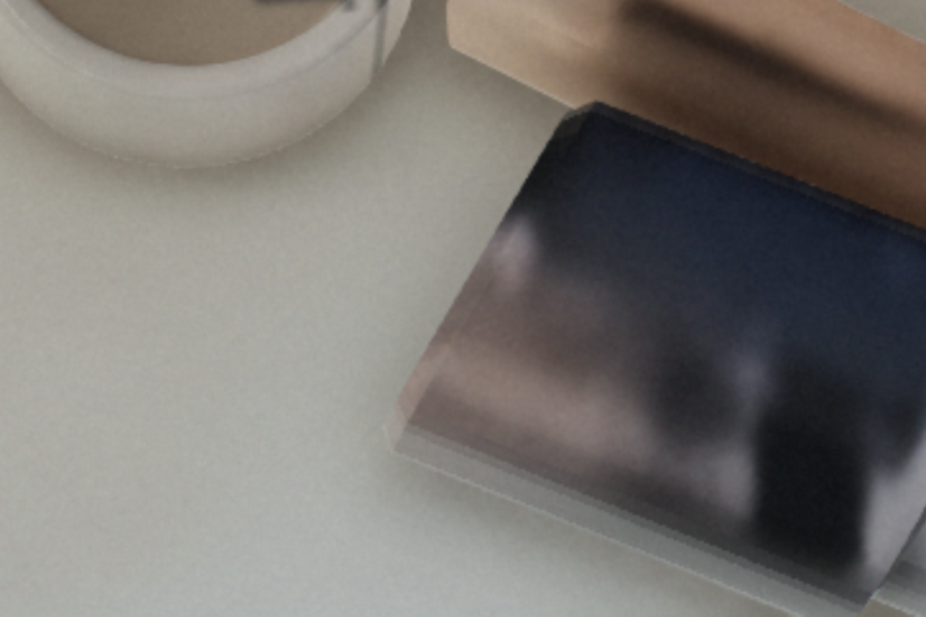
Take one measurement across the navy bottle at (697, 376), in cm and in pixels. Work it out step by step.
True size ≈ 3.9 cm
Endpoints: (630, 548), (778, 171)
Apparent size = √((778 - 630)² + (548 - 171)²) = 405 px
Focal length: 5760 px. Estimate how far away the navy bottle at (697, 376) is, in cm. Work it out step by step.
Distance = focal length × true size / apparent size = 5760 × 3.9 / 405 = 55.5 cm
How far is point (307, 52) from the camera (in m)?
0.56
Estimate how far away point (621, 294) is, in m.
0.54
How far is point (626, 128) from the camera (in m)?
0.55
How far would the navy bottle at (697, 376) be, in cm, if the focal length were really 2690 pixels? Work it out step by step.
Distance = focal length × true size / apparent size = 2690 × 3.9 / 405 = 25.9 cm
